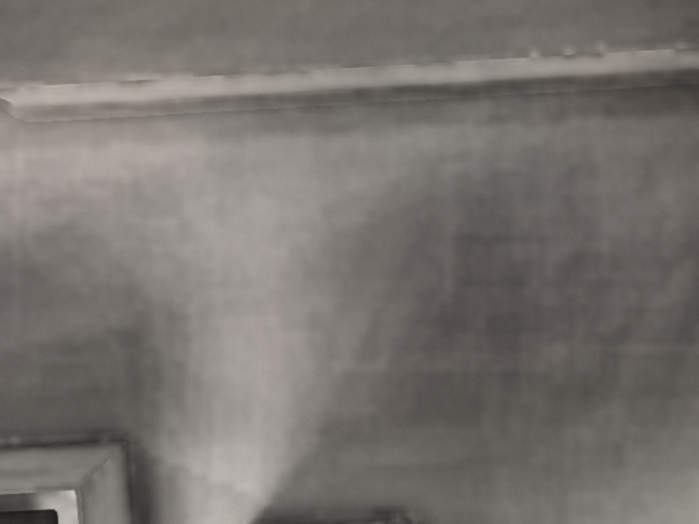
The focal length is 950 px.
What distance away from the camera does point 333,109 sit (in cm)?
10.8

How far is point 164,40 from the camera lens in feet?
0.310

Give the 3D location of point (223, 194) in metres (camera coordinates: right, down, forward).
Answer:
(-0.014, -0.008, 0.109)

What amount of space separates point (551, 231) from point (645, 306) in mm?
14

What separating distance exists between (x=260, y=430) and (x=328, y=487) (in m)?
0.010

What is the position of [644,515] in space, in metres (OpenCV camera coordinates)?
(0.034, 0.030, 0.110)

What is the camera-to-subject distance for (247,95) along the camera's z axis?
107mm

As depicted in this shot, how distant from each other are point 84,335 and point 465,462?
1.82 inches

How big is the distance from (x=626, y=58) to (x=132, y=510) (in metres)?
0.073

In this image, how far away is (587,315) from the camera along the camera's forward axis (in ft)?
0.359

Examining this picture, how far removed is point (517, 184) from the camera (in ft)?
0.357

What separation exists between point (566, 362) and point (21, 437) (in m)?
0.064

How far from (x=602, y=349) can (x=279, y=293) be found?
38mm

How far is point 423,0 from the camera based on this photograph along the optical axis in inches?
3.72

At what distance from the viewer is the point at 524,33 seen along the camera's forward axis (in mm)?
95

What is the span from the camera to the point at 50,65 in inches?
3.72

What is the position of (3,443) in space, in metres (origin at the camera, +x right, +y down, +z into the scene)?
(-0.040, 0.021, 0.109)

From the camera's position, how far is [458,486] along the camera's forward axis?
110 mm
